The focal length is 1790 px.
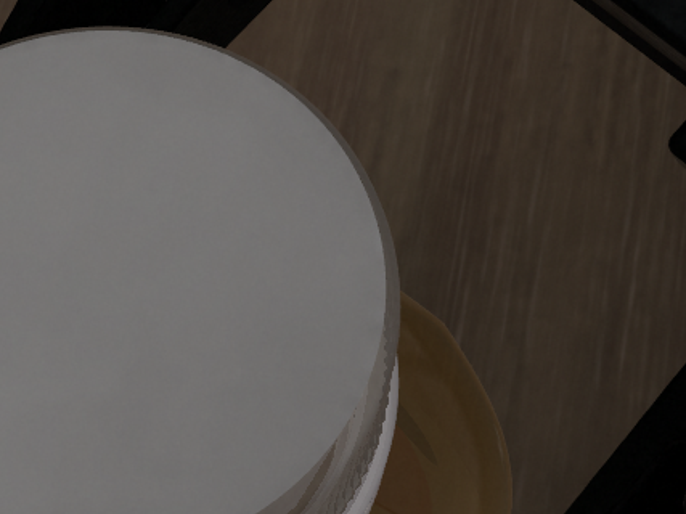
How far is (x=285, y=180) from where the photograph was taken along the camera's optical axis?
0.119m

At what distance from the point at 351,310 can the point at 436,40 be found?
0.348 meters

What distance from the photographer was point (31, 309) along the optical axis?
11.4cm

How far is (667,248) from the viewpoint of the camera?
441 millimetres

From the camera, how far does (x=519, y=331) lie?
42.9 centimetres

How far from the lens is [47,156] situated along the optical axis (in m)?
0.119

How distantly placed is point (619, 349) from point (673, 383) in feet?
0.895

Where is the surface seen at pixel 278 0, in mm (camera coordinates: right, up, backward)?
(-16, 66, -458)

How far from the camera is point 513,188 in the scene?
0.443 m

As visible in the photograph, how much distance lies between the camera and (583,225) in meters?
0.441

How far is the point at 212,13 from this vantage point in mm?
177

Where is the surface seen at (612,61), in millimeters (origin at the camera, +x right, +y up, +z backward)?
(68, 49, -460)

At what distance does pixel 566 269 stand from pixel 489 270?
1.8cm

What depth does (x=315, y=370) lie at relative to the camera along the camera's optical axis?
0.374 feet

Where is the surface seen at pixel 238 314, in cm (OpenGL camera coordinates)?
(-0.7, -0.4, -11.5)
